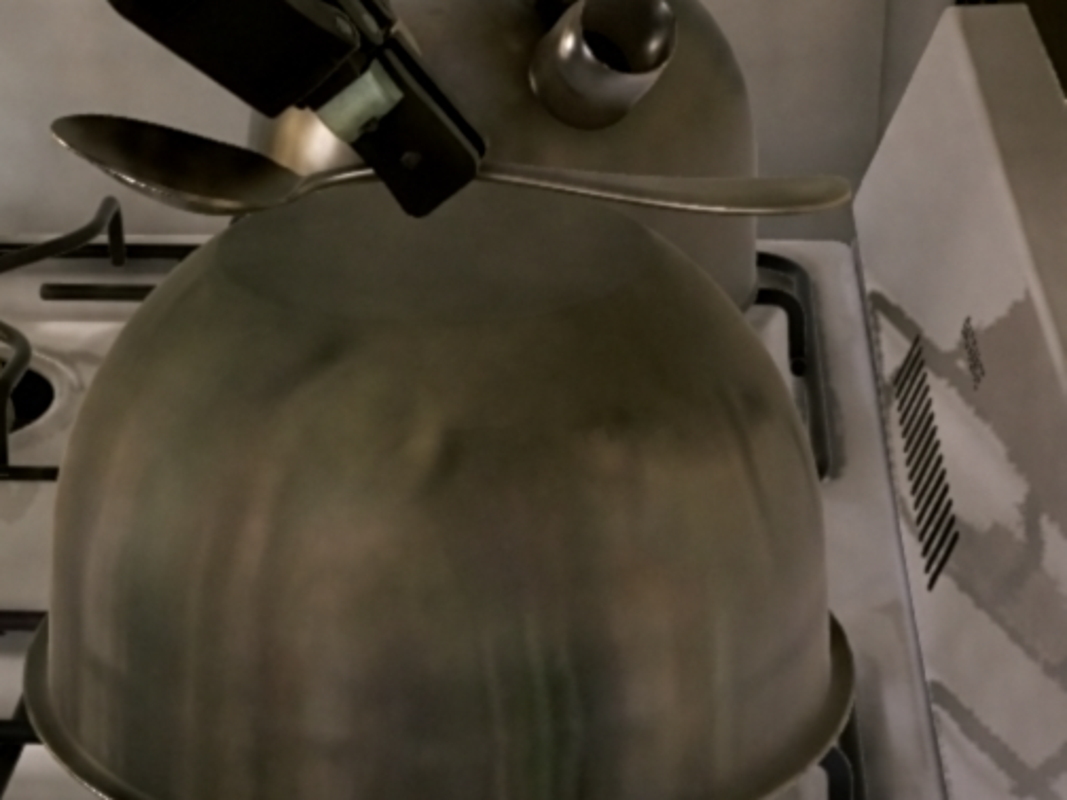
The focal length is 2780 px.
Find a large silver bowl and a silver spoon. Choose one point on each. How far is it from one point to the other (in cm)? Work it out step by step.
Large silver bowl: pixel (388, 606), depth: about 61.7 cm
Silver spoon: pixel (231, 185), depth: about 69.3 cm
Difference across the image: about 10.5 cm
Depth difference = 69.3 - 61.7 = 7.6 cm
Total distance = sqrt(difference across the image^2 + depth difference^2) = sqrt(10.5^2 + 7.6^2) = 13.0 cm
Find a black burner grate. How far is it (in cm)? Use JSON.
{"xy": [39, 252], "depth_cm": 109.4}
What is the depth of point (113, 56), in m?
1.256
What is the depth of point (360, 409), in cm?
62.6
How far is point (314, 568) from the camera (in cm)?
62.0
